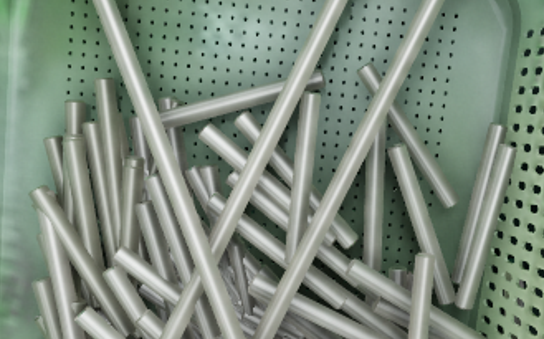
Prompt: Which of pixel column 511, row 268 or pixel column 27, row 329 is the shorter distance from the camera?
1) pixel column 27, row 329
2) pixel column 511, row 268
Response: 2

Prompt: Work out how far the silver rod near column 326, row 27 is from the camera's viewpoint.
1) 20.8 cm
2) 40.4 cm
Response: 1

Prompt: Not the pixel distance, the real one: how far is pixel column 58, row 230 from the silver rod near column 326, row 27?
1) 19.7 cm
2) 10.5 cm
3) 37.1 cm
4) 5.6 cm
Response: 2

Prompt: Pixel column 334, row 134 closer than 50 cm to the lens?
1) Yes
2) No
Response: 1

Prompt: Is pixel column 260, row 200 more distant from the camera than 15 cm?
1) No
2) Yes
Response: 2

